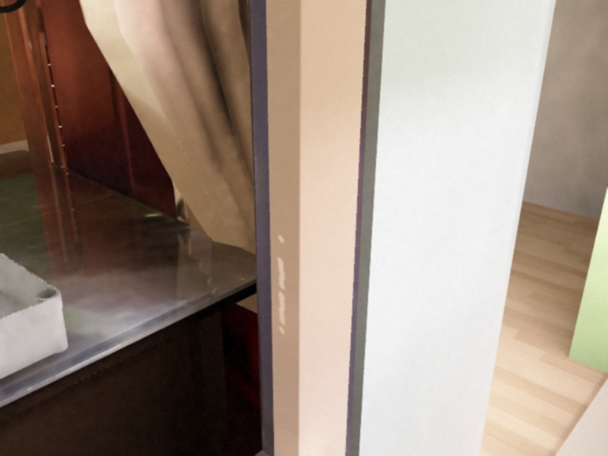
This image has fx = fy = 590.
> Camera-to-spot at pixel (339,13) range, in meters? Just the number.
0.371
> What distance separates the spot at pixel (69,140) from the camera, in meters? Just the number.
0.930
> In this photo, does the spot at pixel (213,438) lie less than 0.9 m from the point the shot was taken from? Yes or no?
Yes.
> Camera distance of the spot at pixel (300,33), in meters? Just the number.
0.351
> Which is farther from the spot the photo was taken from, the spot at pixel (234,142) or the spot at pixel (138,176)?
spot at pixel (138,176)
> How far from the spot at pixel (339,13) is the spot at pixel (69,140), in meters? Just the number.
0.681
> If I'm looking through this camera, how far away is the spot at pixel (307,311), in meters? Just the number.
0.437
